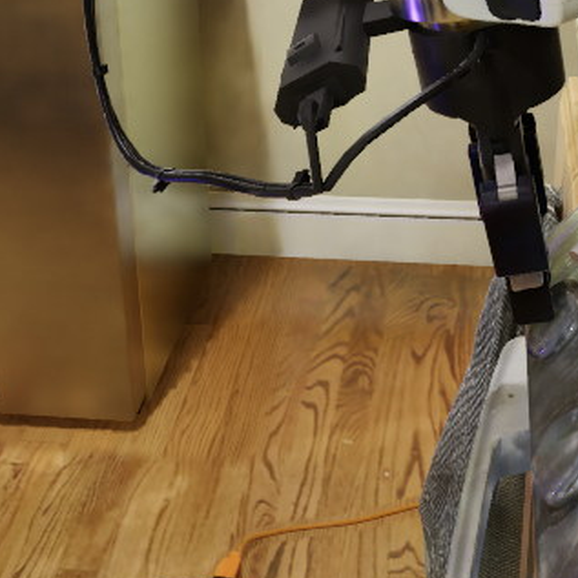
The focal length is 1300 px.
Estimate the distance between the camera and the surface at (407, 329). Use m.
around 2.5 meters
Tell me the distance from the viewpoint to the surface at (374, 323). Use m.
around 2.5 meters
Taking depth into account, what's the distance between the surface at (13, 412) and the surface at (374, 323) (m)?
around 0.7 meters
